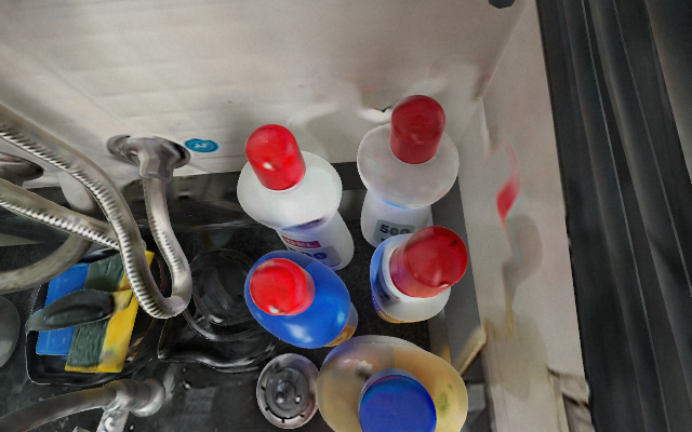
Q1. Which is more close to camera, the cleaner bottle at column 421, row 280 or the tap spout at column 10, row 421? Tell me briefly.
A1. the cleaner bottle

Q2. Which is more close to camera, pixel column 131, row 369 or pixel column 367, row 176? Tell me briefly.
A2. pixel column 367, row 176

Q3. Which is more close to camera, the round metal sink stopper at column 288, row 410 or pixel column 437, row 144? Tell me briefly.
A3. pixel column 437, row 144

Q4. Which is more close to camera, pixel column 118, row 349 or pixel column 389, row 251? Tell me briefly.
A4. pixel column 389, row 251

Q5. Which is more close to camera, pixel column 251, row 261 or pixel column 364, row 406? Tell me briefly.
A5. pixel column 364, row 406

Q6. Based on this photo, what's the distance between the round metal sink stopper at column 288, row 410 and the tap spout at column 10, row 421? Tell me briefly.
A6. Best guess: 207 millimeters.

